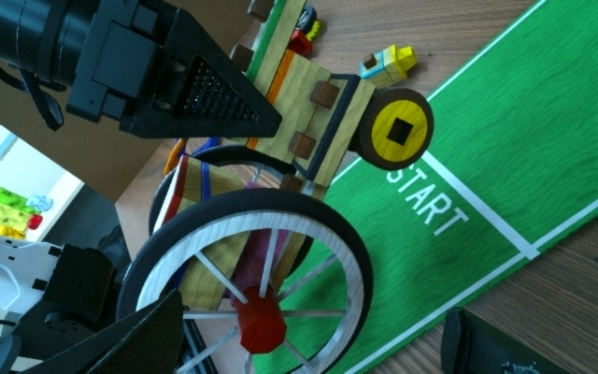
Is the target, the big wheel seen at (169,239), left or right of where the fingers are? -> left
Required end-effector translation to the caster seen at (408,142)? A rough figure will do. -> 6 cm right, then 1 cm up, then 14 cm forward
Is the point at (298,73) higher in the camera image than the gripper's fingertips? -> yes
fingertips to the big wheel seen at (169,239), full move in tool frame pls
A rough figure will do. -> 7 cm left, then 2 cm down, then 7 cm forward
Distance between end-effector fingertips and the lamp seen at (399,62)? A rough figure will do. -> about 38 cm
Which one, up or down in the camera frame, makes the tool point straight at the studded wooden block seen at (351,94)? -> up
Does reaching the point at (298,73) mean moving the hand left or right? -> left
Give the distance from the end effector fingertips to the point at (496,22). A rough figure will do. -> about 41 cm
